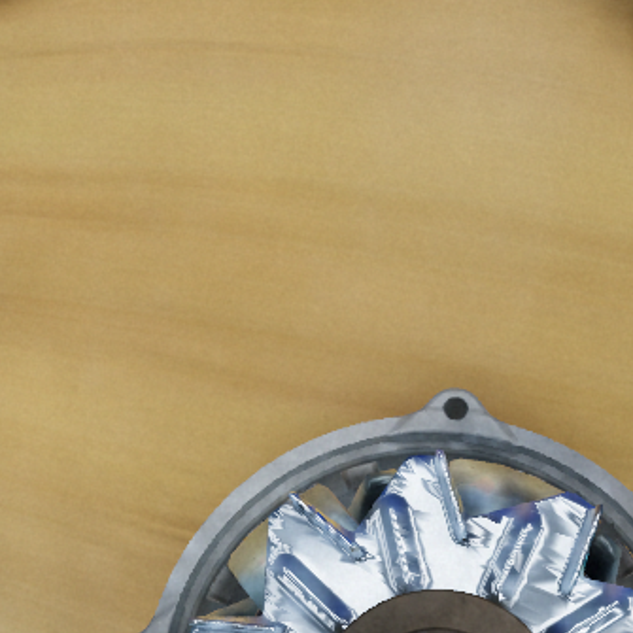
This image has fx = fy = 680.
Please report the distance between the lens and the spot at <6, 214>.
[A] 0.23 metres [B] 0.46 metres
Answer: [A] 0.23 metres
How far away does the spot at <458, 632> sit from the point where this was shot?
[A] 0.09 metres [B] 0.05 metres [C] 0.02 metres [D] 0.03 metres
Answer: [A] 0.09 metres
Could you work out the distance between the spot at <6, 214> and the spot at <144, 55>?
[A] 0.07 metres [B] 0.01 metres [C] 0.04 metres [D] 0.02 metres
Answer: [A] 0.07 metres
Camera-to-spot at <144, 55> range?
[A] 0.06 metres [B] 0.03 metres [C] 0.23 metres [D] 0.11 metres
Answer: [C] 0.23 metres
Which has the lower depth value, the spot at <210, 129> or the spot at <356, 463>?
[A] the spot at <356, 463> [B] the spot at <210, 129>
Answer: [A] the spot at <356, 463>
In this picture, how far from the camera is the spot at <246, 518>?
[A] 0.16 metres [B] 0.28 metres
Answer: [A] 0.16 metres
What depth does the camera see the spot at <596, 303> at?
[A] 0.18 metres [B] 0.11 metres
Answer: [A] 0.18 metres
